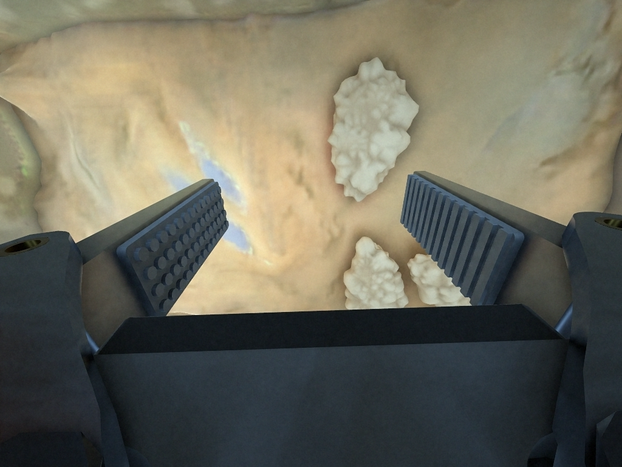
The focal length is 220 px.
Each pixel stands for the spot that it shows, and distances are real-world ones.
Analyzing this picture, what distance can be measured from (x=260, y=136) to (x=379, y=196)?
115 mm

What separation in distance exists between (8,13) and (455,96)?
11.90 inches

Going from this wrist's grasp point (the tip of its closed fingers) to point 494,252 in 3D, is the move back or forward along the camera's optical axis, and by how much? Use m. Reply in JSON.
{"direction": "back", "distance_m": 0.058}

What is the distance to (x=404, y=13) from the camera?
0.489ft

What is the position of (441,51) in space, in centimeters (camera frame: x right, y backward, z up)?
(9.1, -15.5, 12.6)

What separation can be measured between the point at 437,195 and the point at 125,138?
0.258 meters

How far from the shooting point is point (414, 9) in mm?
148

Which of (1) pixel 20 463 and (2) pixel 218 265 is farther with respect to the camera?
(2) pixel 218 265

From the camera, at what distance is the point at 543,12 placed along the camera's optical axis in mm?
141

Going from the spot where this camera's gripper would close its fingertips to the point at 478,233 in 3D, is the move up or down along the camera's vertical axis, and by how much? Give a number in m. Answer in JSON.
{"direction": "down", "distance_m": 0.019}

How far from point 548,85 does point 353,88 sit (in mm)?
134

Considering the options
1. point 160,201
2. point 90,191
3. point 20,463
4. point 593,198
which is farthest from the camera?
point 90,191

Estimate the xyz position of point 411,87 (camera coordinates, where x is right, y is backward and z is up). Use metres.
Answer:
(0.075, -0.166, 0.108)

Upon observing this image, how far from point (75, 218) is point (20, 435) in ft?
0.935

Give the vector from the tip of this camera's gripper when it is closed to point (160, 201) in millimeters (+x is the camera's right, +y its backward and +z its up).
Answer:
(-48, 38, -9)

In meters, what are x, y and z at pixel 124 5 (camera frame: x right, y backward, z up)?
(-0.118, -0.141, 0.144)

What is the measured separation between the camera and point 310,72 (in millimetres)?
171

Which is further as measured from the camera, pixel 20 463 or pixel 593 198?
pixel 593 198

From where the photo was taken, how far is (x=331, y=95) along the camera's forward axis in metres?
0.175

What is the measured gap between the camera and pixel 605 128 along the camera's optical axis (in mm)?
158

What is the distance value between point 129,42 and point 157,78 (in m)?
0.023

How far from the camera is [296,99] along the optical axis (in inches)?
7.01

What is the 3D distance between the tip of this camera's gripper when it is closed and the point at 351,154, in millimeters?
75

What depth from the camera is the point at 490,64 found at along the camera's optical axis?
153 mm

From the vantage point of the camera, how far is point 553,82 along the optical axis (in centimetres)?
15.2

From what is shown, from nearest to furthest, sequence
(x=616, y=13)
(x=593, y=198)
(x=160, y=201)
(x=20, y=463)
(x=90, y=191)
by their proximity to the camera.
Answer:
(x=20, y=463), (x=160, y=201), (x=616, y=13), (x=593, y=198), (x=90, y=191)

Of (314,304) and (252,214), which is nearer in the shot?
(252,214)
